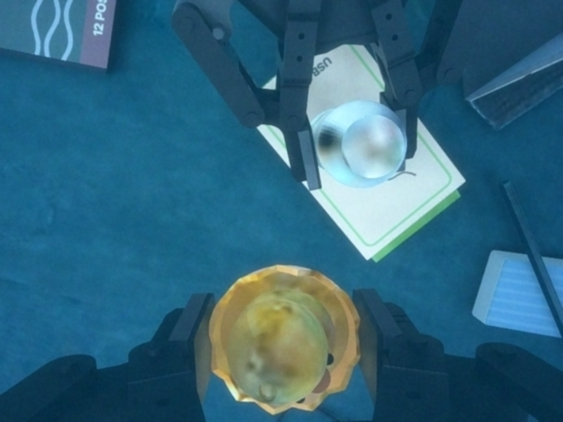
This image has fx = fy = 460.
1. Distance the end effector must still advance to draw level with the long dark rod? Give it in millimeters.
164 millimeters ahead.
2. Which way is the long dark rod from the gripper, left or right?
For the long dark rod, it's right.
